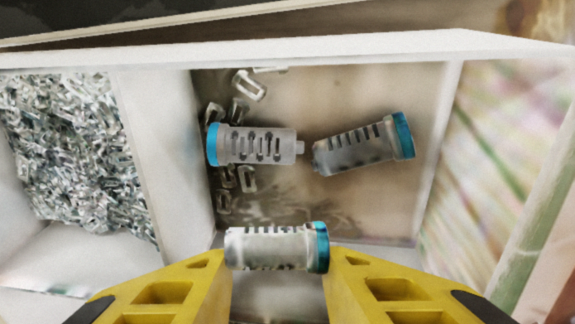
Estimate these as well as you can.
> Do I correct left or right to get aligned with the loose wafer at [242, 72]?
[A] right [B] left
B
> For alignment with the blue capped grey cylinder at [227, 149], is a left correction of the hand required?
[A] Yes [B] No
A
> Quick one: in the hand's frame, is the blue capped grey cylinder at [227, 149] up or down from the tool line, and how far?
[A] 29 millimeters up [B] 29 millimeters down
A
